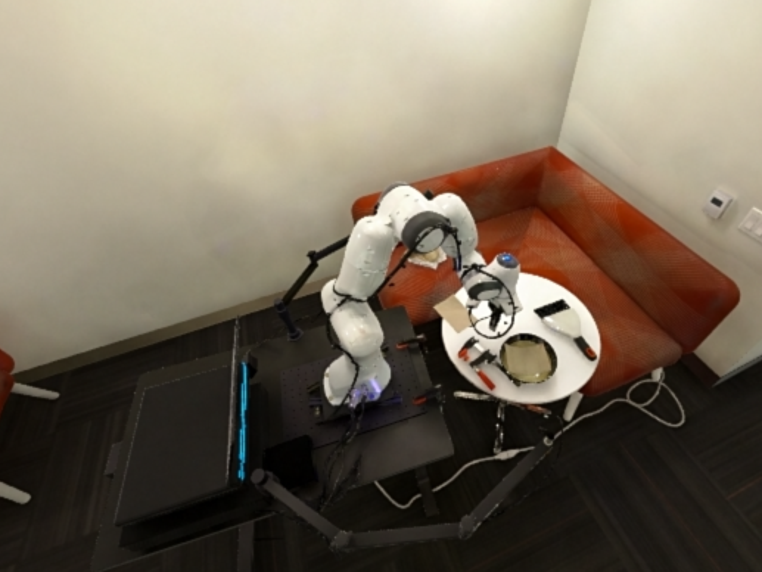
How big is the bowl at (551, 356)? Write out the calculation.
Physical span ≈ 19.8 cm
Edge pixels: (500, 358), (556, 358)
Span in pixels = 556 - 500 = 56 px
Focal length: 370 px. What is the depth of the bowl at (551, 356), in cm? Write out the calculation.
Depth = focal length * physical span / span in pixels = 370 * 19.8 / 56 = 130.8 cm
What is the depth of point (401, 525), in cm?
167.3
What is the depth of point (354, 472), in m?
1.100
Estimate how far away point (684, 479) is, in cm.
173.1
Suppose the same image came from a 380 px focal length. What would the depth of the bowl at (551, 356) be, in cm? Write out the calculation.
Depth = focal length * physical span / span in pixels = 380 * 19.8 / 56 = 134.4 cm
